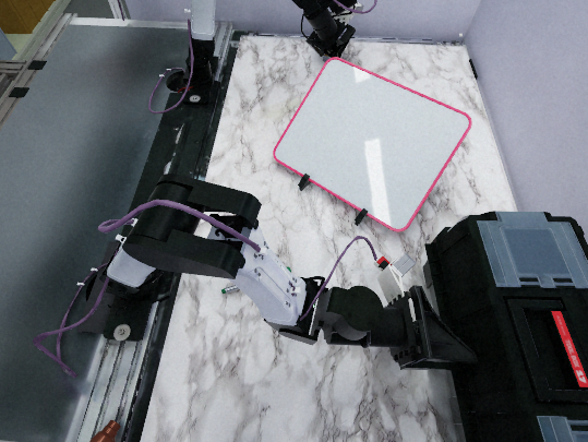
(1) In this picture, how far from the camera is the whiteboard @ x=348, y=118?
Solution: 80.7 cm
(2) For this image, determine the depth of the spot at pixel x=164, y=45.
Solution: 108.7 cm
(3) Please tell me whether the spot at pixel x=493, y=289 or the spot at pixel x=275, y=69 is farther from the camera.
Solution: the spot at pixel x=275, y=69
